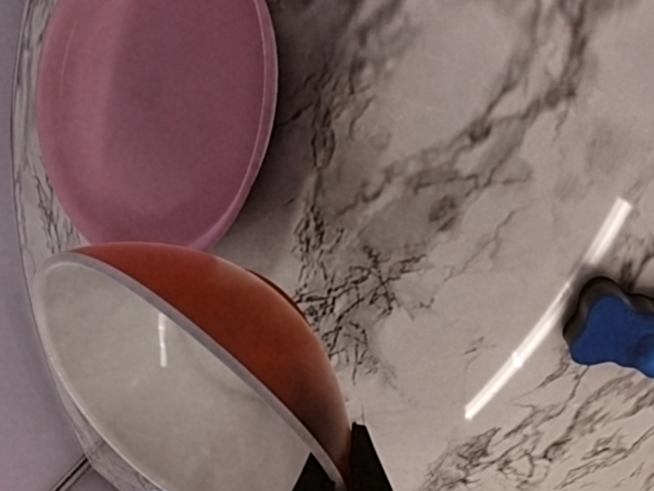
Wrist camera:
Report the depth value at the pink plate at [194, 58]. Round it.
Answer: It's 15 centimetres away.
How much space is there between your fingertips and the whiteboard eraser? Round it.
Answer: Estimated at 12 centimetres.
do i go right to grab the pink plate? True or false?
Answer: false
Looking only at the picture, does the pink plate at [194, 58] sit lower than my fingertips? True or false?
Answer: False.
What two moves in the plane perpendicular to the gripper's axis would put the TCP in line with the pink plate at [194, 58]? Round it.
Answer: It's 8 centimetres left and 11 centimetres up in the gripper's frame.
